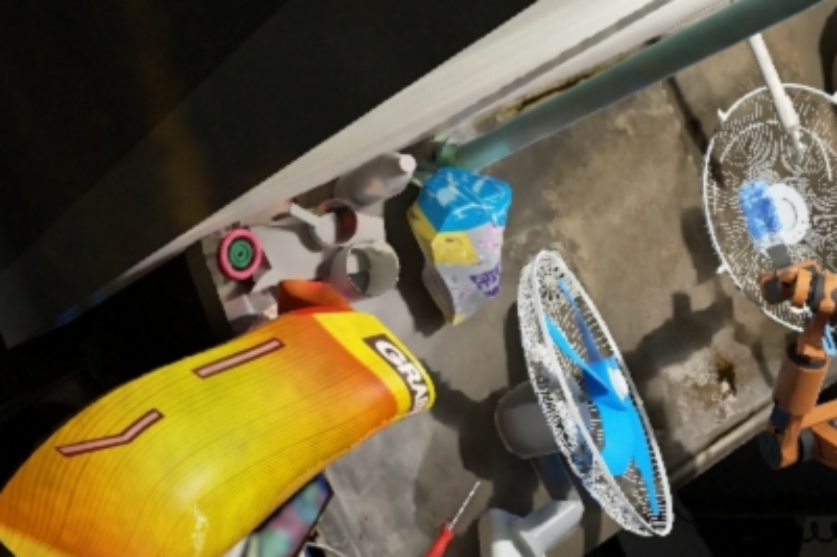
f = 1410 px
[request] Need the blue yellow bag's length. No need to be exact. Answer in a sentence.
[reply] My estimate is 0.2m.
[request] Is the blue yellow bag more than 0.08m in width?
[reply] yes
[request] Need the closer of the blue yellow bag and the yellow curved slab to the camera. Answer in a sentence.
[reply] That would be the yellow curved slab.
